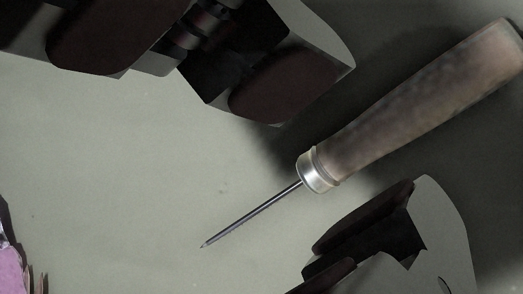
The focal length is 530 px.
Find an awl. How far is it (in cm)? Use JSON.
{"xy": [449, 88], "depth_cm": 16.5}
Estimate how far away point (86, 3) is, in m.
0.098
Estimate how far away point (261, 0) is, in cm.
13.9
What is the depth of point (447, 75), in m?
0.165
